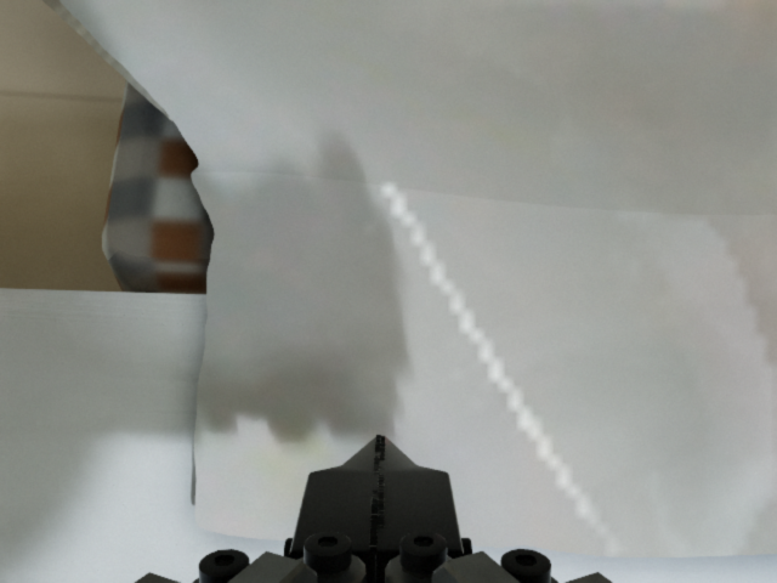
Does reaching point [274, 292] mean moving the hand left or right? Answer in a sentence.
Relative to the end effector, point [274, 292] falls on the left.
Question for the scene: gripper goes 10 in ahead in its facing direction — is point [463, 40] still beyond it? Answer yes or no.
No
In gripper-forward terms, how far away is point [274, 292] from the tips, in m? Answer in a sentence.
The forward distance from the fingertips along the gripper's axis to point [274, 292] is 0.045 m.
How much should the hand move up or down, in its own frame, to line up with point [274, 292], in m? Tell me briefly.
Move 0.026 m up.
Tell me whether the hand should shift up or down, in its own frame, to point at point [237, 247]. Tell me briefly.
Go up.
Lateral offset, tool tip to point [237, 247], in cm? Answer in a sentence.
The arm's lateral step to align the jaws with point [237, 247] is 4.1 cm left.
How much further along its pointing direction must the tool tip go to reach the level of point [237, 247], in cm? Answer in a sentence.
For the fingertips to be even with point [237, 247], the arm must advance 5.1 cm.
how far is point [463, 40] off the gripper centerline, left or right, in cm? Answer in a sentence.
Lining my fingers up with point [463, 40] takes a sideways move of 2.8 cm right.
